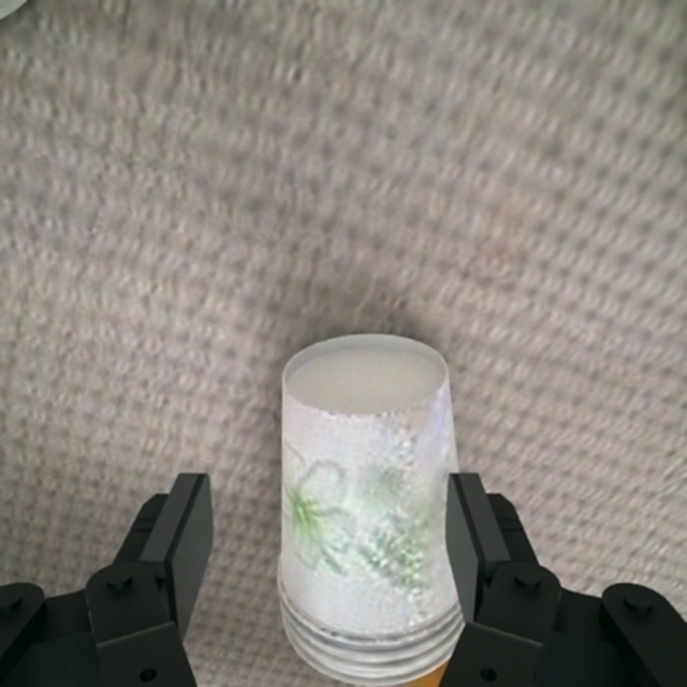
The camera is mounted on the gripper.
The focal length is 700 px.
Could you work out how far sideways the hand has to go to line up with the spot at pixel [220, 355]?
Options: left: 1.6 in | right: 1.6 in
left: 1.6 in
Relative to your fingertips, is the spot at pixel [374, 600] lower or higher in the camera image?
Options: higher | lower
lower
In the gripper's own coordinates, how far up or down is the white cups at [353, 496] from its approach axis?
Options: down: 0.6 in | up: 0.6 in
down: 0.6 in
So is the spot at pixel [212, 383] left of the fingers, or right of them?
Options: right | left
left
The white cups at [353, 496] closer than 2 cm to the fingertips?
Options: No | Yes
No
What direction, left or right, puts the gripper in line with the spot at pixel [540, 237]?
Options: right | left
right
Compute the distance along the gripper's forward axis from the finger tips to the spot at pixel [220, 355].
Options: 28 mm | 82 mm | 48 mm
82 mm
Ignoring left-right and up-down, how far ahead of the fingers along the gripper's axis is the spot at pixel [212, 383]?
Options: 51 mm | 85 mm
85 mm
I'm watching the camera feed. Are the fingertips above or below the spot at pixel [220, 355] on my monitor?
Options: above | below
below
